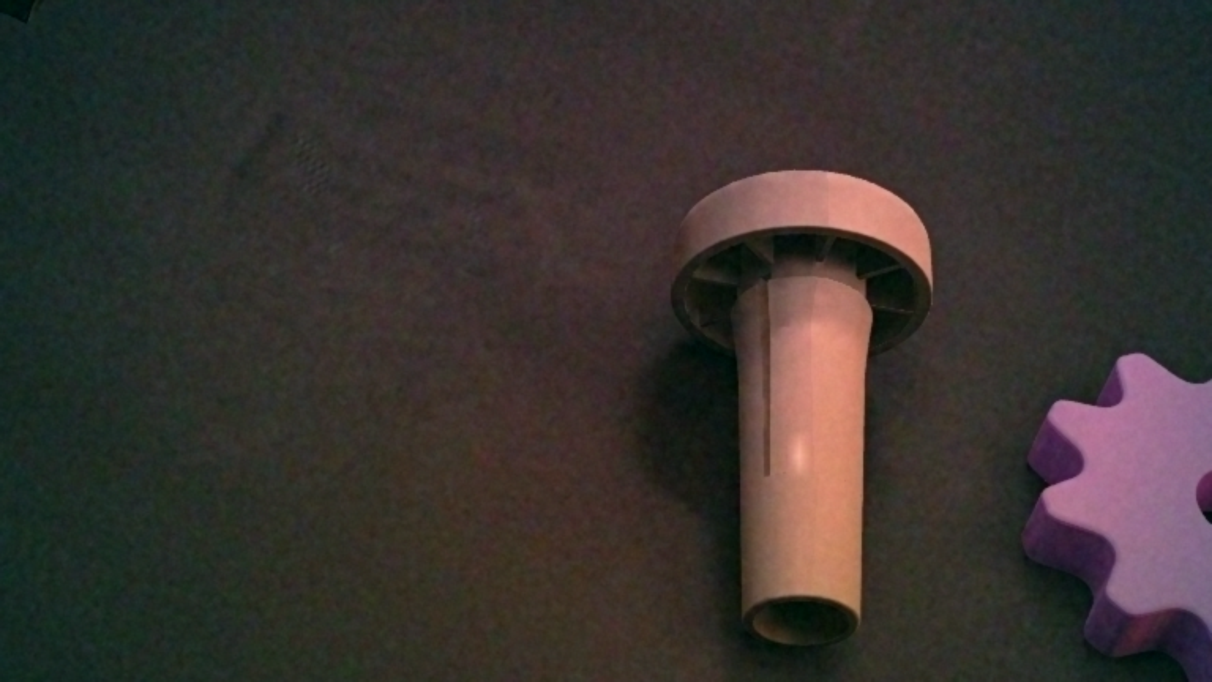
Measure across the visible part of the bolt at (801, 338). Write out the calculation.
Real size: about 5.9 cm
Endpoints: (801, 170), (801, 648)
Apparent size = 648 - 170 = 478 px
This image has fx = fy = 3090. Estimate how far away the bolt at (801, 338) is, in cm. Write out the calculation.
Distance from the camera = focal length * real size / apparent size = 3090 * 5.9 / 478 = 38.1 cm
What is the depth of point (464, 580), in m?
0.371
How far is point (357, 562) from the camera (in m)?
0.370
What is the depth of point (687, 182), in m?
0.429
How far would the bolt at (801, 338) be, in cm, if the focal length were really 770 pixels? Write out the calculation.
Distance from the camera = focal length * real size / apparent size = 770 * 5.9 / 478 = 9.5 cm
